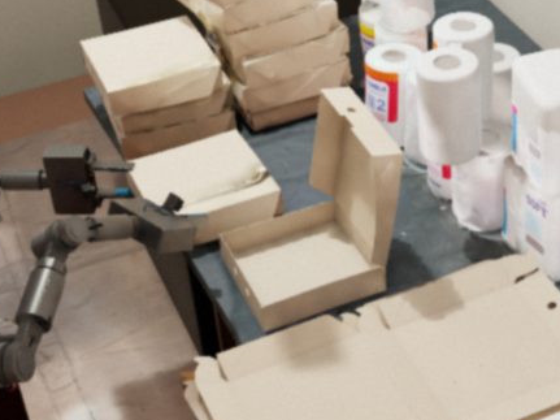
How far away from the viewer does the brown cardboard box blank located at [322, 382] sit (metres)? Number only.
2.32
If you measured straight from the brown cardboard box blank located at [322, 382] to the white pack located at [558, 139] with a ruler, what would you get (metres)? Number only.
0.56
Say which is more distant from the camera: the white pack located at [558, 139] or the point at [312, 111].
point at [312, 111]
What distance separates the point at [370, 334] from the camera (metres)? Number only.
2.40
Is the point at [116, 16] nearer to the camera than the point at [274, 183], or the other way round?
point at [274, 183]
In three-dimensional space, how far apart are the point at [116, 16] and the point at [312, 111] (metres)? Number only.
0.77
